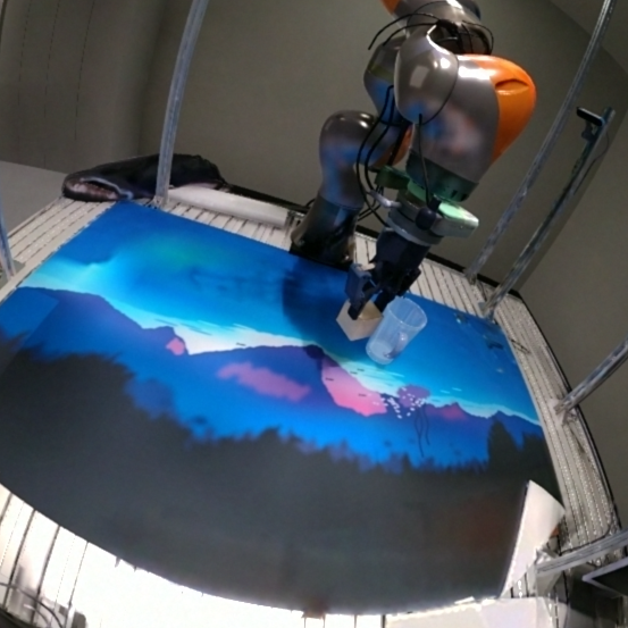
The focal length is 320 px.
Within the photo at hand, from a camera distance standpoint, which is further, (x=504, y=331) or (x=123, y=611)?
(x=504, y=331)

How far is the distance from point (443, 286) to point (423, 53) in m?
0.89

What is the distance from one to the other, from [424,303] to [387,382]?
37.3 cm

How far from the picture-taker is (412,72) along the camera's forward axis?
0.872 feet

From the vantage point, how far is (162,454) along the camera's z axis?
1.301ft

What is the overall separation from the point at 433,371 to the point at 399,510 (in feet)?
1.16

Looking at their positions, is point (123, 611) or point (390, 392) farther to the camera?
point (390, 392)

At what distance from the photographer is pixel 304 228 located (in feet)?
2.90

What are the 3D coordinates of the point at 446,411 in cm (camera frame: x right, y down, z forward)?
(28.3, 21.1, 62.9)

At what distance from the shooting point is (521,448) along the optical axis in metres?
0.61

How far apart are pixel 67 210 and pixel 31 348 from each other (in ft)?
1.68

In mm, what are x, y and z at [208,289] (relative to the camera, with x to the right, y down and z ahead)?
(-230, -53, 673)

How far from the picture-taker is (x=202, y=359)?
1.775ft

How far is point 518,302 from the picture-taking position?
1.22m

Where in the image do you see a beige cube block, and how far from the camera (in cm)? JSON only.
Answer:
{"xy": [370, 317], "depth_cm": 52.1}

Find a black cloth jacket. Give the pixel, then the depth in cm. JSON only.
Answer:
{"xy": [103, 179], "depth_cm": 78.5}

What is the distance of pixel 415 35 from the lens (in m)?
0.28

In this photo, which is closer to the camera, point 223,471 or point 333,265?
point 223,471

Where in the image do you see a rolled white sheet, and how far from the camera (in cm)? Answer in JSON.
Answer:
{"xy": [195, 198], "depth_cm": 88.6}

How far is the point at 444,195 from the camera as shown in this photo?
1.145 feet
